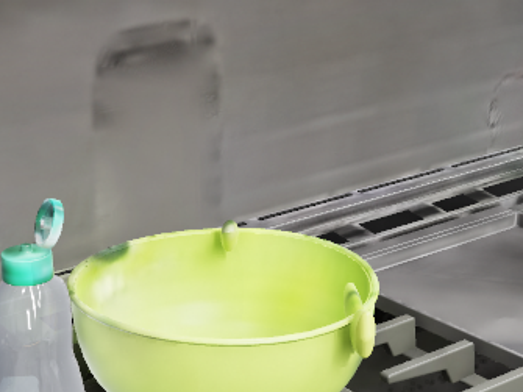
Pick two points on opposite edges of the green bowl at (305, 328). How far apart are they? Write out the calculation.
Actual size ≈ 18.2 cm
Edge pixels: (84, 356), (375, 299)
Apparent size = √((375 - 84)² + (356 - 299)²) = 297 px
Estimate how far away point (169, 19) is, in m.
1.094
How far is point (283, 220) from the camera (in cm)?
118.3
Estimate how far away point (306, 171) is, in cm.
123.2
